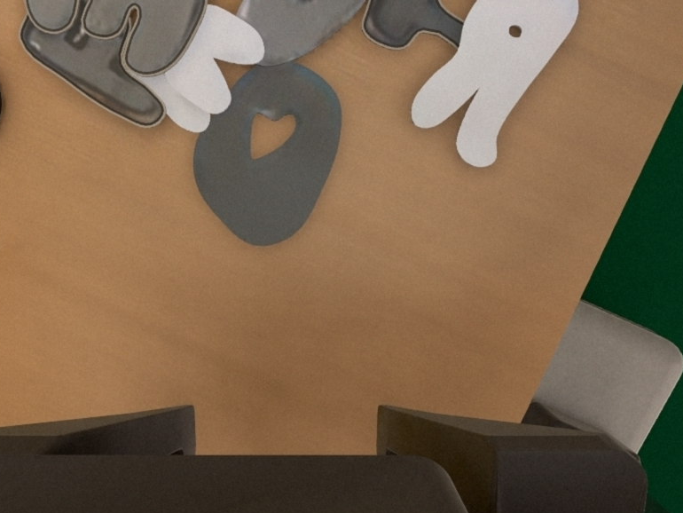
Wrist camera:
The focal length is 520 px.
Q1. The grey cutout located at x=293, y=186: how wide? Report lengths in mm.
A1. around 48 mm

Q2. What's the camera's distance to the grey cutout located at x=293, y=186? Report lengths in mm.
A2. around 200 mm

